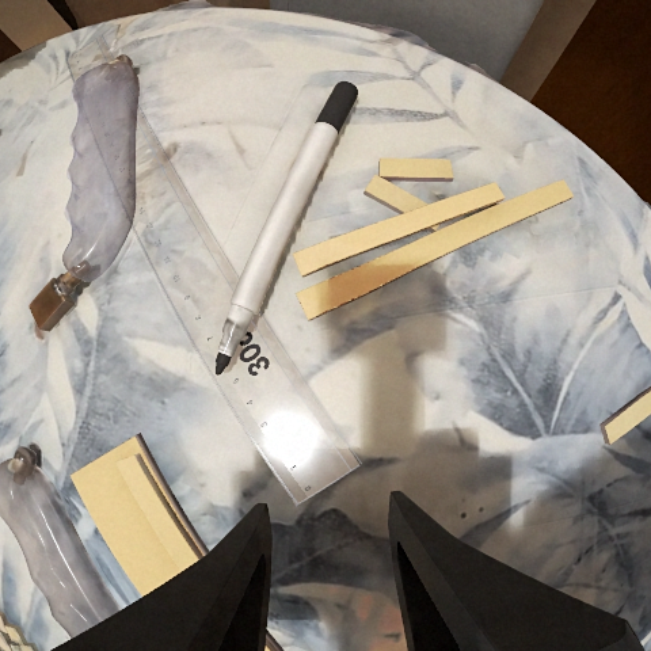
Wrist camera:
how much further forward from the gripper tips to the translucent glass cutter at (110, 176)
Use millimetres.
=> about 75 mm
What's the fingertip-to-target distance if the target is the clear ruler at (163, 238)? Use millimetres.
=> about 129 mm
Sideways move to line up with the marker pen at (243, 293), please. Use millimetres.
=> left: 30 mm
